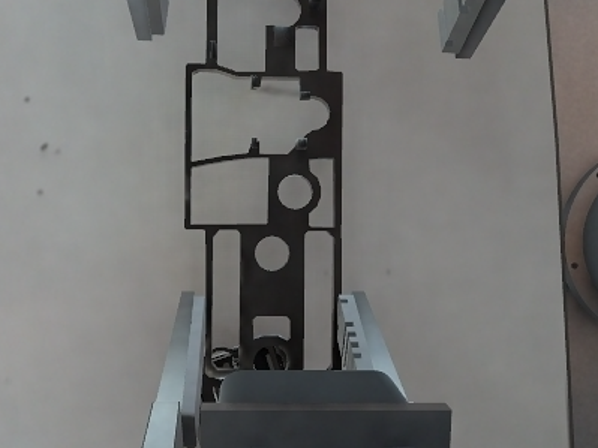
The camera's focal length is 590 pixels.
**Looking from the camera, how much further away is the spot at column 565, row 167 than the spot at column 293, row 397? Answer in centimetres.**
54.1

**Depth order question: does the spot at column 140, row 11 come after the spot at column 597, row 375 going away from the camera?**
Nope

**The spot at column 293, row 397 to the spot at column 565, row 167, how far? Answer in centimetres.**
60.4

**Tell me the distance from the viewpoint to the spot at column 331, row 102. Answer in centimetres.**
17.0

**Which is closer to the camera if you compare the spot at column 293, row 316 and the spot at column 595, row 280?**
spot at column 293, row 316

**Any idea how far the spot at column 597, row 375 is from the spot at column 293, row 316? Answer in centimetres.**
54.3

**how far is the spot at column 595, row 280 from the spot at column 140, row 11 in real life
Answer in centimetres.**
56.6

